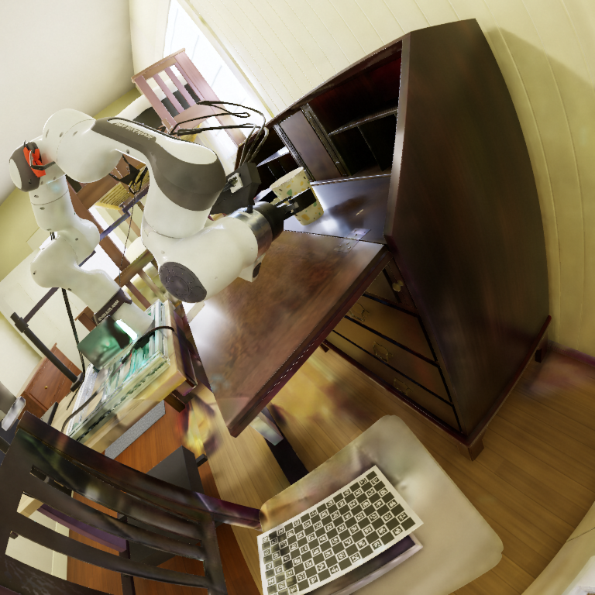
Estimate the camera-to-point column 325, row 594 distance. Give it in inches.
11.7 inches.
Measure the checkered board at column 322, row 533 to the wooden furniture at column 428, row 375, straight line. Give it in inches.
15.4 inches.
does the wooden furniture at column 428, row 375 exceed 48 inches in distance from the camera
No.
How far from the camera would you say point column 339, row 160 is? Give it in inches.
29.8 inches.
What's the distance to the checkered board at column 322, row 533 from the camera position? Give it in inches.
16.2 inches.
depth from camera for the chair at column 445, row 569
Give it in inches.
11.5 inches.
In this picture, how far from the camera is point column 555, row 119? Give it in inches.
16.3 inches.
